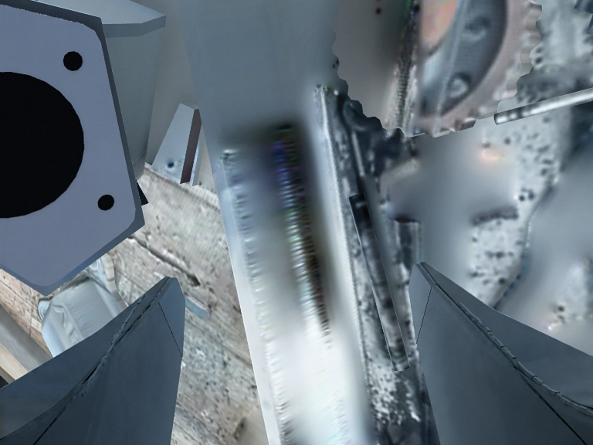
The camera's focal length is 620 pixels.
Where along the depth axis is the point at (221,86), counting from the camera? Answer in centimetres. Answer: 27.5
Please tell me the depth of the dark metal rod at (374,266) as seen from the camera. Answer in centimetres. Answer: 28.8
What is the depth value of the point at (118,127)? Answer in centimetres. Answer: 24.3
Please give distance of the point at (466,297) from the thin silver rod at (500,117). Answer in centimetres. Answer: 14.7
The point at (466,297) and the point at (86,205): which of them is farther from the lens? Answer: point at (86,205)
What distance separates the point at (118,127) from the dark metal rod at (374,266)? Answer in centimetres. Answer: 12.8
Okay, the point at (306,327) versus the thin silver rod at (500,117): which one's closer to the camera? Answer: thin silver rod at (500,117)
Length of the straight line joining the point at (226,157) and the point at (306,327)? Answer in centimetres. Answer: 9.2
